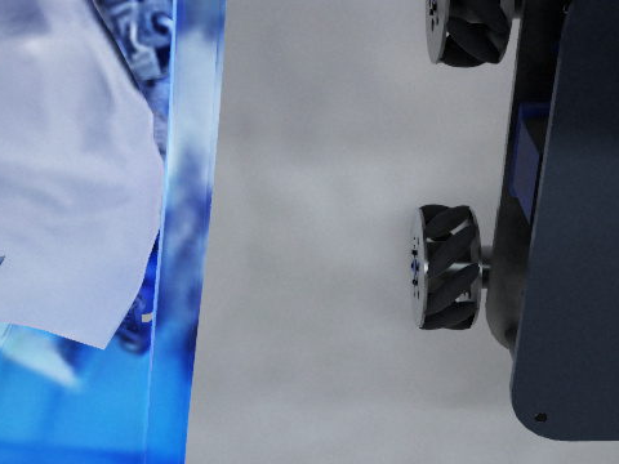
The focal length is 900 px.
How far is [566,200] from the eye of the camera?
0.755 meters

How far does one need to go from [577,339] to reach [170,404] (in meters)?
0.551

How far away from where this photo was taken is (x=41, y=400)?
45.0cm

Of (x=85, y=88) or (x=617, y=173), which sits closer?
(x=85, y=88)

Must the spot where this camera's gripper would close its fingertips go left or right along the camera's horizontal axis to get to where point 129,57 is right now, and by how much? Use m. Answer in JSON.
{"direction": "left", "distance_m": 0.080}

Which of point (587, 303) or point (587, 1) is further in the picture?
point (587, 303)

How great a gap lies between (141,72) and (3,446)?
18.6cm

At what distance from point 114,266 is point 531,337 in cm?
50.1

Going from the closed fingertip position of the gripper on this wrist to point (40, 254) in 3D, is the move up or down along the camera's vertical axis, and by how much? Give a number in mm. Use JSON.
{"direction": "down", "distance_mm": 39}

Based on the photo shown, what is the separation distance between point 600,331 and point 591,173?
0.556 ft

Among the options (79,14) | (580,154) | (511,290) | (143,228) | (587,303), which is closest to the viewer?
(79,14)

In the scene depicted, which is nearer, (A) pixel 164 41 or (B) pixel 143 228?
(A) pixel 164 41

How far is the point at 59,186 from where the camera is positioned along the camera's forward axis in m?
0.421

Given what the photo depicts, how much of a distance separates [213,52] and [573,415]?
70.1 centimetres

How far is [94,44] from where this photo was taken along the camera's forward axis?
387 mm

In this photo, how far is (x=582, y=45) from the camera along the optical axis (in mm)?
685

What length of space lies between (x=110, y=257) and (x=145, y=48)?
10.3cm

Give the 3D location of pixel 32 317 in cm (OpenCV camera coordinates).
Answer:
(-13.8, 4.3, 45.2)

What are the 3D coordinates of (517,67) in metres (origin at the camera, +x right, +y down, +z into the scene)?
(0.194, -0.154, 0.835)

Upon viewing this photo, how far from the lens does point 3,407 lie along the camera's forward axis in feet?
1.453

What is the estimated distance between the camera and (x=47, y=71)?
390 mm

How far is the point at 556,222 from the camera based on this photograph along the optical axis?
2.514 ft

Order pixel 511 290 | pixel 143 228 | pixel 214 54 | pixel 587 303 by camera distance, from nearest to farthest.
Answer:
pixel 214 54, pixel 143 228, pixel 587 303, pixel 511 290

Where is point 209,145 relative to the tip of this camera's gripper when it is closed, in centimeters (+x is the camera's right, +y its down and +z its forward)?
(-3.4, -0.1, 19.3)

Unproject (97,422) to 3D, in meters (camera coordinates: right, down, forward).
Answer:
(-0.104, 0.093, 0.443)

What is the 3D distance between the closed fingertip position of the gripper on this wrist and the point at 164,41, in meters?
0.298

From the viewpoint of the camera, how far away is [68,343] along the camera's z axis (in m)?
0.486
